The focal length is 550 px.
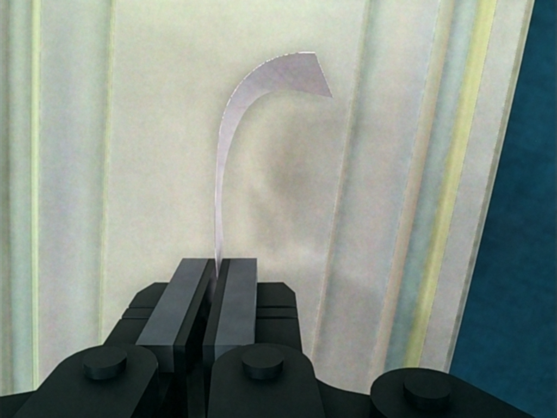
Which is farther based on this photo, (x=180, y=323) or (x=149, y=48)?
(x=149, y=48)

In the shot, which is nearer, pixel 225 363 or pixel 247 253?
pixel 225 363

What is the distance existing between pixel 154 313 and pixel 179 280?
0.042ft

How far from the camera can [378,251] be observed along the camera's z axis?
5.21 inches

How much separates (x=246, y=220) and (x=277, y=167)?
15 mm

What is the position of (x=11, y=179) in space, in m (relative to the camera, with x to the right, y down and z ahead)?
(-0.065, -0.007, 0.134)

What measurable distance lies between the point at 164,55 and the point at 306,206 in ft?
0.151

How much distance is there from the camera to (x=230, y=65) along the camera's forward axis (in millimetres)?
119

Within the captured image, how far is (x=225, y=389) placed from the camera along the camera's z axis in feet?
0.199

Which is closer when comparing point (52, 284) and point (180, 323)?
point (180, 323)

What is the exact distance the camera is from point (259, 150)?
12.4cm

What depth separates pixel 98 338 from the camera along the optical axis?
5.56 inches

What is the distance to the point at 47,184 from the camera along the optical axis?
0.128 meters

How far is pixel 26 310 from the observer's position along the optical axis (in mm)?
145

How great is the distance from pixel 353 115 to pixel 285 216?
0.092 feet

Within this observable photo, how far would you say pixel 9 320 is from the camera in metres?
0.144

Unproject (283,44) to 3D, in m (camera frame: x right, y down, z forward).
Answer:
(0.001, -0.035, 0.118)

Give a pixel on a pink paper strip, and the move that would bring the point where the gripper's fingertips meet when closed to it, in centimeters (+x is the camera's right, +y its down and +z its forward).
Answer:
(267, 80), offset (0.9, -4.3, -0.8)
